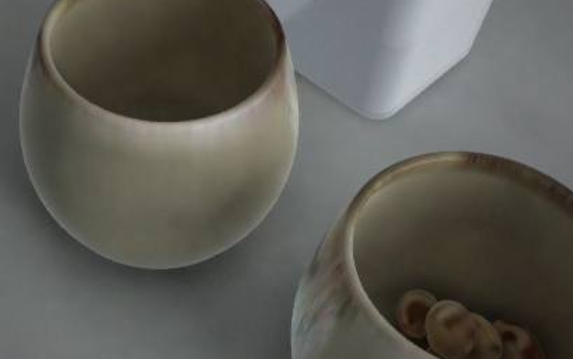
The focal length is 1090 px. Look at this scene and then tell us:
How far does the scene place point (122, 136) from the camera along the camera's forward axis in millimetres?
262

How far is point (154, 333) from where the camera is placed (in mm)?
295

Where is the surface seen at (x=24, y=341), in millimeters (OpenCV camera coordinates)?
(-70, 43, 289)

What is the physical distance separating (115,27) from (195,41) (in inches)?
0.97

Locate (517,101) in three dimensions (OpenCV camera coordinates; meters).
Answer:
(0.077, -0.026, 0.371)

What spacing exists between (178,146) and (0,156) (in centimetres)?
9.0

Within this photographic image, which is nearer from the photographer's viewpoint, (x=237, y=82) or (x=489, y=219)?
(x=489, y=219)

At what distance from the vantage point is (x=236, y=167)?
10.82 inches

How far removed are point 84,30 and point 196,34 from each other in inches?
1.35

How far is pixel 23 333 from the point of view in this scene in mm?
290

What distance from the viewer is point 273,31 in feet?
0.945

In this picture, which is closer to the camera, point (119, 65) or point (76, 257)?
point (76, 257)

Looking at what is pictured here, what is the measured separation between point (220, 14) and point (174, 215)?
0.227 ft

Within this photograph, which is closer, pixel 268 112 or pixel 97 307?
pixel 268 112

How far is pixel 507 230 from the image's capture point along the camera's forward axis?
0.290 m

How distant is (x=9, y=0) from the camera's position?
1.231 ft

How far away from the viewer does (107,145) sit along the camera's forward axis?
264 millimetres

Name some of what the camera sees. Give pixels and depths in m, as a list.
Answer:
- cream ceramic cup (187, 72): 0.337 m
- white plastic cup (356, 45): 0.336 m
